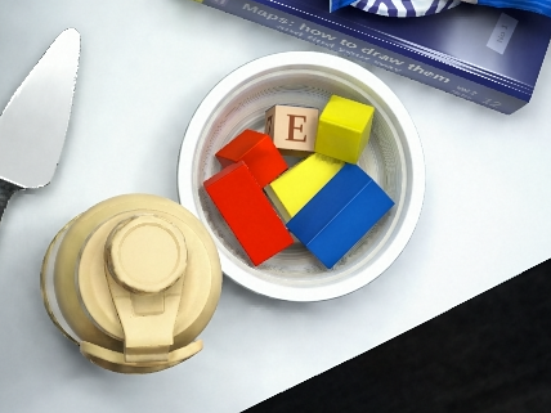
Query: Guess how far the yellow block seen at (348, 134) is from the lens.
Result: 114.3cm.
Query: What's farther from the viewpoint: the spot at (30, 339) or the spot at (502, 313)?
Result: Probably the spot at (502, 313).
Query: what's the real distance the blue block seen at (317, 230) to the yellow block seen at (348, 134)
Result: My estimate is 6.3cm.
Query: Is the spot at (231, 85) less than 50cm out from the lens?
Result: No
